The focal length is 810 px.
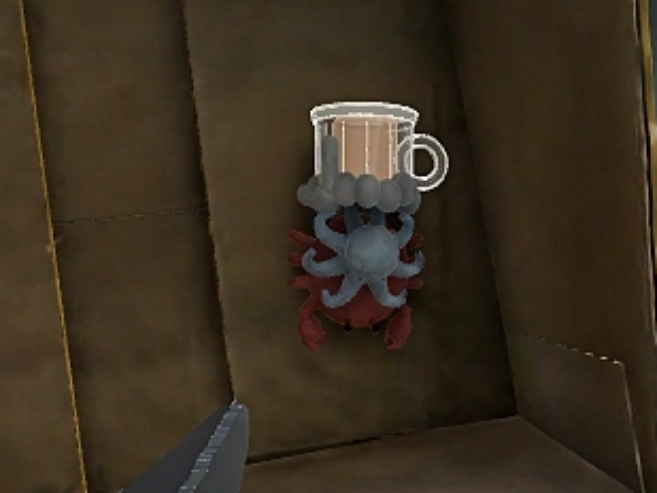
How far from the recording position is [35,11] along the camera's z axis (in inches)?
8.33

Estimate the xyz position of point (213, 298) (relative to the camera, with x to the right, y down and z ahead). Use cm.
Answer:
(-3.0, 1.4, 22.0)

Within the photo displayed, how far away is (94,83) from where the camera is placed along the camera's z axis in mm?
214

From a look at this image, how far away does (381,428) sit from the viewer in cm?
22.1

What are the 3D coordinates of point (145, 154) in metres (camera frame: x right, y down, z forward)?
(-0.046, -0.024, 0.216)

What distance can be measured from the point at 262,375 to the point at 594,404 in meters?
0.085

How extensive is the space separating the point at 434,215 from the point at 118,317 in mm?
88

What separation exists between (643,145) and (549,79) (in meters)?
0.037

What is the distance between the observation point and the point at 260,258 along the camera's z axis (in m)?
0.213

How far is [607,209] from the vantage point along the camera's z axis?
0.531ft

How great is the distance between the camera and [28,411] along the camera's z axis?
20.8cm

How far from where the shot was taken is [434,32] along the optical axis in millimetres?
227

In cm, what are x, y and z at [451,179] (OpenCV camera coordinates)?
(3.5, -1.9, 22.8)

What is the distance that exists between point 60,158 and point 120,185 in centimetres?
1.5

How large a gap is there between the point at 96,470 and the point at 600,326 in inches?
5.18

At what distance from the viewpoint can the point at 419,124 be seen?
0.226 metres

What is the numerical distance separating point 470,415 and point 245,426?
12.7 cm

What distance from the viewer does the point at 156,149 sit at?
0.712 ft
